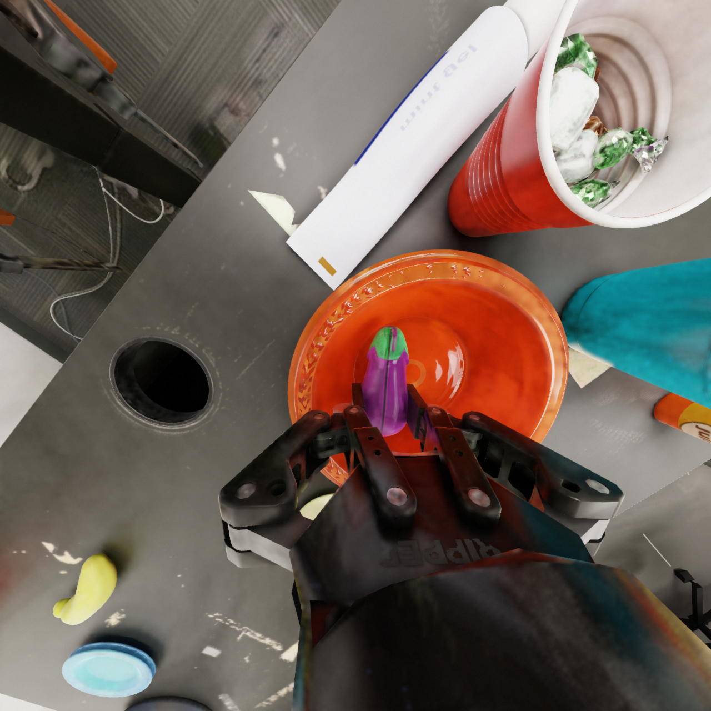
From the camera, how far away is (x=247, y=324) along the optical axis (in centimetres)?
17.7

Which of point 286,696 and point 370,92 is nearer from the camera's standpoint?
point 370,92

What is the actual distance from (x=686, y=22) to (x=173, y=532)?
0.45 metres

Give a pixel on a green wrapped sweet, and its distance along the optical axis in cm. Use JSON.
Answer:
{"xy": [608, 151], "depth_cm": 9.2}

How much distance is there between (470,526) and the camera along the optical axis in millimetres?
66

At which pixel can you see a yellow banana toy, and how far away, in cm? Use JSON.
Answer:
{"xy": [88, 600], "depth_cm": 21.9}

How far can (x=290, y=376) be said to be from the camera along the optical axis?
14.0 cm

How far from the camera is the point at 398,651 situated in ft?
0.10

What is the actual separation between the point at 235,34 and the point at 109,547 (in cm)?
120.7

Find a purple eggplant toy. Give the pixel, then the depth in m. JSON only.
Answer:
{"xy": [381, 355], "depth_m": 0.144}

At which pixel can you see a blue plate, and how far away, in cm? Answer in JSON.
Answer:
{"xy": [128, 680], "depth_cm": 28.9}

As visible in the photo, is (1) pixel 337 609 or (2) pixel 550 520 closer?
(1) pixel 337 609

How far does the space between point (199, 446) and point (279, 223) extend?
0.657 feet

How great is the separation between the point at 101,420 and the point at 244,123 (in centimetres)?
95.7

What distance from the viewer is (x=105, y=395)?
0.19 meters

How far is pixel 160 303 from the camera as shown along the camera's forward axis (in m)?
0.17

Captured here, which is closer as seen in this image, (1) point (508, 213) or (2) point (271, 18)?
(1) point (508, 213)

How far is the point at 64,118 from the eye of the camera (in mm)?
281

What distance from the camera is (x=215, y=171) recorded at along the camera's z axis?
148mm

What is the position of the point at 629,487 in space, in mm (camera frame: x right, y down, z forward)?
(292, 141, 245)

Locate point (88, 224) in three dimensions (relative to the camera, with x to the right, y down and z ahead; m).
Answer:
(-0.909, -0.448, 0.782)
